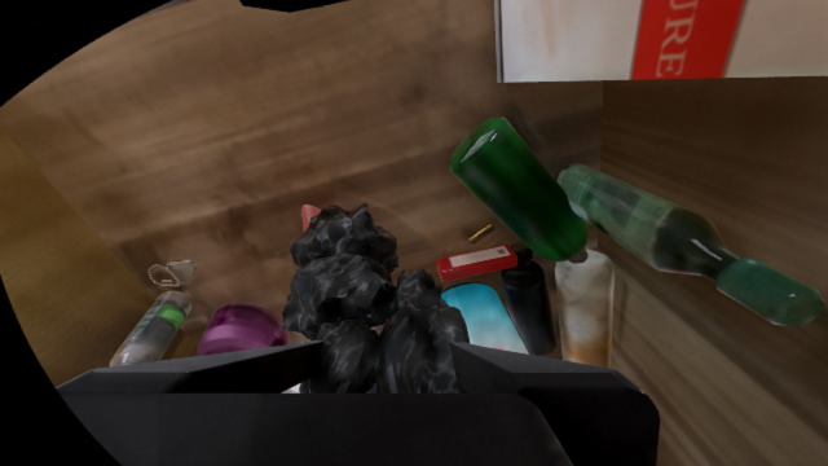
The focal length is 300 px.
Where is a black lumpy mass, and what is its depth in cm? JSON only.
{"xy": [339, 271], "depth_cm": 12.5}
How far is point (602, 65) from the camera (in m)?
0.10
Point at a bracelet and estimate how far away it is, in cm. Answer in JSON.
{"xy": [177, 272], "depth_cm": 23.3}
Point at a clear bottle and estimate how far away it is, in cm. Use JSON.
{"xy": [163, 332], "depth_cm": 21.3}
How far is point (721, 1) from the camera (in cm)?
6.5
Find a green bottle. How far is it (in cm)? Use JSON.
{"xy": [661, 228], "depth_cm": 13.9}
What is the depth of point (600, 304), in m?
0.24
